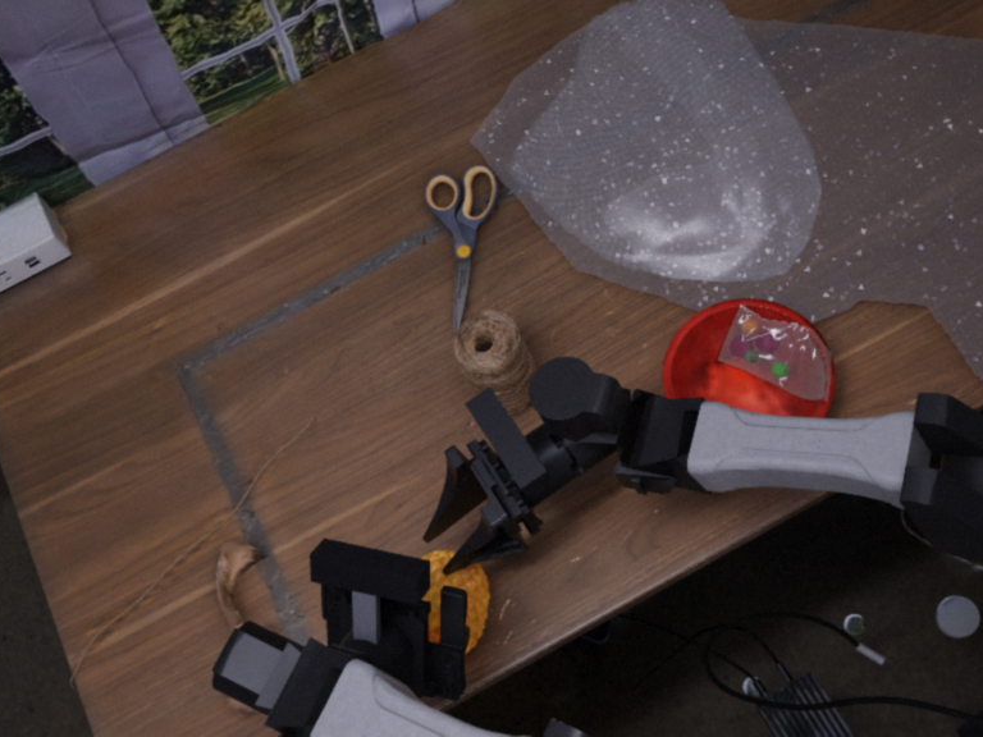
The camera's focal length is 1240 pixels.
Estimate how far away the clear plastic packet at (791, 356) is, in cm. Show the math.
Real span ≈ 10.8 cm
Edges: (728, 332), (830, 372)
Span in pixels = sqrt((830 - 728)^2 + (372 - 332)^2) = 110 px
Depth = focal length * real span / span in pixels = 1240 * 10.8 / 110 = 121.7 cm
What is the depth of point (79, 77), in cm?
129.1
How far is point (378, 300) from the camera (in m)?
1.35
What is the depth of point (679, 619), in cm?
203.1
